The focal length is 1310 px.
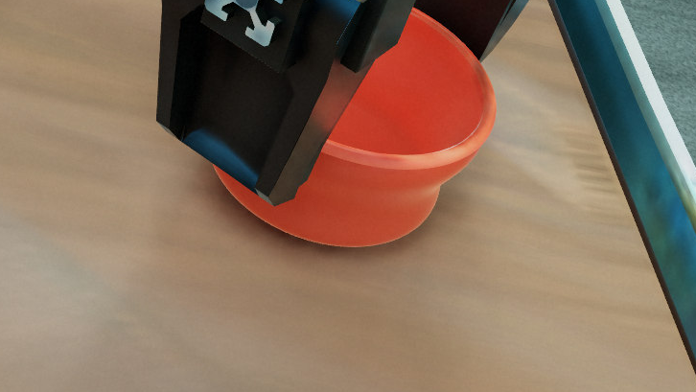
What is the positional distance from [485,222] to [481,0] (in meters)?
0.04

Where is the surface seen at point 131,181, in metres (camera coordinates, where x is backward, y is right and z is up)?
(-0.217, -0.036, 0.002)

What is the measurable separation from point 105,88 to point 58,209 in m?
0.03

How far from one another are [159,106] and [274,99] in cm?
1.7

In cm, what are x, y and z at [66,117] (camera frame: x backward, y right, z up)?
(-22.4, -4.8, 1.3)

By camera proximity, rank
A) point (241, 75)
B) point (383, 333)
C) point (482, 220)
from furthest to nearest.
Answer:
point (482, 220) → point (383, 333) → point (241, 75)

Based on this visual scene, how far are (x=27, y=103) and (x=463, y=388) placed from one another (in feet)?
0.29

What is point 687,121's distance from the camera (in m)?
1.64

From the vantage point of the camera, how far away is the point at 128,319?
194 mm

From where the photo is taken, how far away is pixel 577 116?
271 millimetres

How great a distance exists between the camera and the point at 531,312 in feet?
0.73

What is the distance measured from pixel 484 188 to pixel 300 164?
2.63 inches

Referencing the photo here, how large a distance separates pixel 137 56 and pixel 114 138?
25mm

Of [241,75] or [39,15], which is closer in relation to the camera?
[241,75]

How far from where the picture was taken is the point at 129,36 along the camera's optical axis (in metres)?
0.25

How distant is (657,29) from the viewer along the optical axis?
1.80m

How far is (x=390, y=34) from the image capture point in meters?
0.16

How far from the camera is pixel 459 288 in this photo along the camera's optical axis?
0.726 ft

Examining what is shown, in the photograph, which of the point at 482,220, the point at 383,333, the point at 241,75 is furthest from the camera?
the point at 482,220

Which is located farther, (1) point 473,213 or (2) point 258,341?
(1) point 473,213

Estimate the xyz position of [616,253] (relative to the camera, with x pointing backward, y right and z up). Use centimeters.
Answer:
(-24.1, 5.0, -1.1)

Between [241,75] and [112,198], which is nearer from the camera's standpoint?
[241,75]

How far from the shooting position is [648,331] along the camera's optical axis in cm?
22.8
